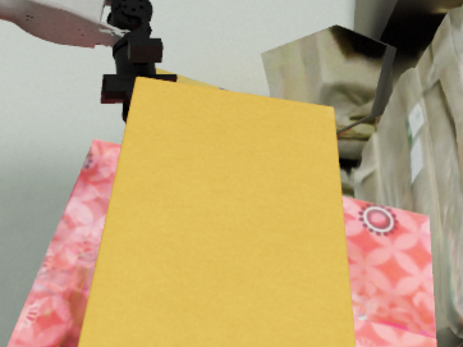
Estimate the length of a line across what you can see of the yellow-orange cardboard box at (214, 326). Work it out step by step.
Real span ≈ 22.8 cm
Edges: (85, 310), (355, 344)
Apparent span = √((355 − 85)² + (344 − 310)²) = 272 px
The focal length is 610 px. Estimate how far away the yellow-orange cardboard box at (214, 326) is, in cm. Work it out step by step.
Depth = focal length × real span / apparent span = 610 × 22.8 / 272 = 51.1 cm
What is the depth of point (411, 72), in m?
1.600
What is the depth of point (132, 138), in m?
0.632
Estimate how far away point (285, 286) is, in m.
0.545
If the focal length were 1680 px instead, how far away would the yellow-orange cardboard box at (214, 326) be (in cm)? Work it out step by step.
Depth = focal length × real span / apparent span = 1680 × 22.8 / 272 = 140.8 cm
